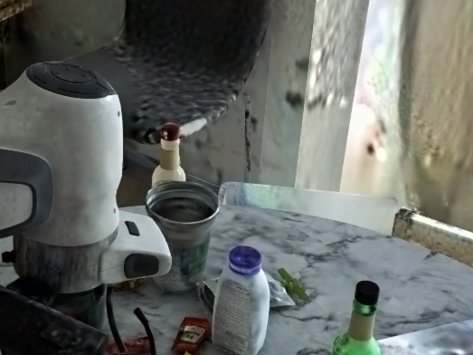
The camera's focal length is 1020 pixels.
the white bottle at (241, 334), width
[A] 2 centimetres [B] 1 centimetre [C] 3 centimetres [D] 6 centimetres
[D] 6 centimetres
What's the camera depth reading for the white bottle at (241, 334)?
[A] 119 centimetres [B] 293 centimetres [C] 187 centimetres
[A] 119 centimetres
